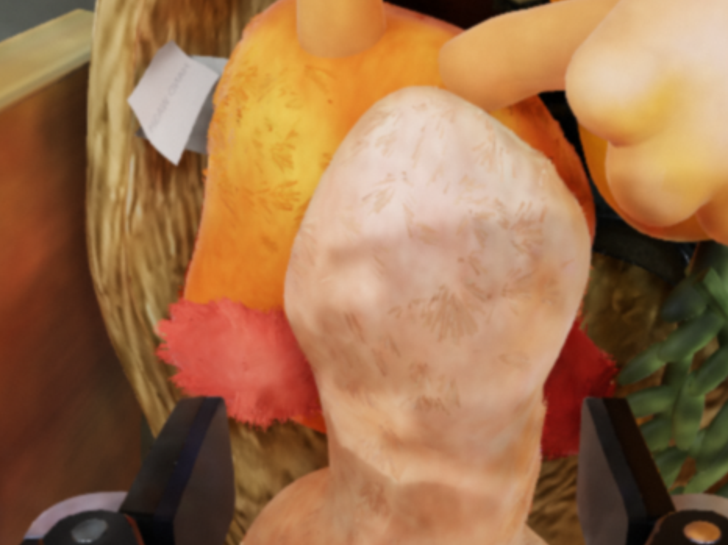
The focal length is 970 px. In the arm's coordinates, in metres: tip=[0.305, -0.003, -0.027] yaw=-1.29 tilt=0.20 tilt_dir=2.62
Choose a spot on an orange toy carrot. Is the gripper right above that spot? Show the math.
Orange toy carrot: pixel (708, 286)
Where the gripper would land: (424, 375)
Error right in the picture ≈ 0.050 m
Error up in the picture ≈ 0.020 m
Picture right, in the arm's axes = (cos(yaw), sin(yaw)) = (cos(-1.29), sin(-1.29)) = (0.277, -0.961)
Picture up, in the arm's axes = (-sin(yaw), cos(yaw)) = (0.961, 0.277)
Move = error right * picture right + error up * picture up = 0.050 * (0.277, -0.961) + 0.020 * (0.961, 0.277) = (0.033, -0.043) m
Target = tip + move = (0.305, -0.003) + (0.033, -0.043) = (0.338, -0.046) m
Distance to move = sqrt(0.033^2 + (-0.043)^2) = 0.054 m
Lined up (within 0.02 m)? 0.054 >= 0.02, so no
